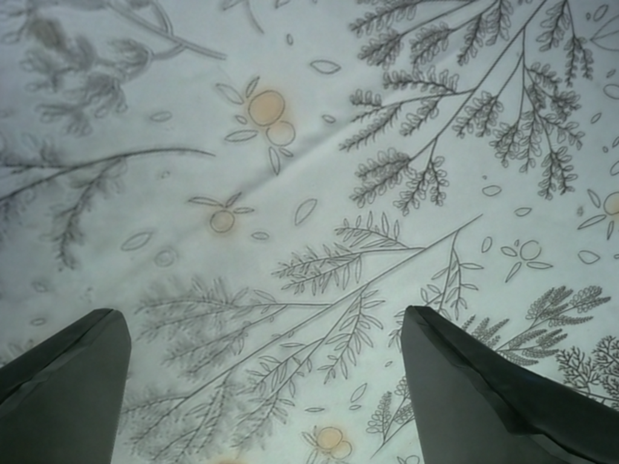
estimated depth of the spot at pixel 341,374 - 27.8 centimetres
the spot at pixel 11,219 observed depth - 24.4 centimetres
the spot at pixel 303,83 depth estimate - 24.6 centimetres
the spot at pixel 337,290 distance to camera - 26.9 centimetres
the spot at pixel 332,279 camera depth - 26.7 centimetres
the spot at pixel 324,460 camera distance - 28.8 centimetres
the spot at pixel 321,241 observed depth - 26.2 centimetres
